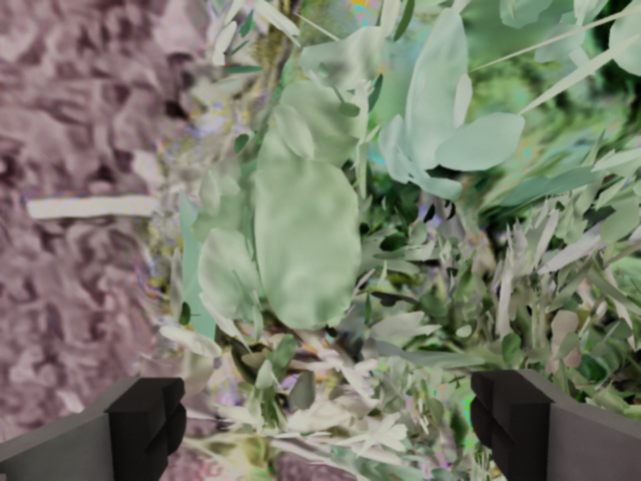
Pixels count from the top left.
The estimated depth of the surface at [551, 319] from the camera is 9.2 in.
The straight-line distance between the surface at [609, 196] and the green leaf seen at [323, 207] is 5.0 in.
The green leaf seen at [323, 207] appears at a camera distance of 6.4 in.
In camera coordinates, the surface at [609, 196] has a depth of 5.5 in.
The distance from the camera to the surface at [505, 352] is 6.9 in.
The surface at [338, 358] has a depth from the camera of 7.8 in.
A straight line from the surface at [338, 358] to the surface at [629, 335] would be 7.6 in long.
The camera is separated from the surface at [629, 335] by 8.3 in.
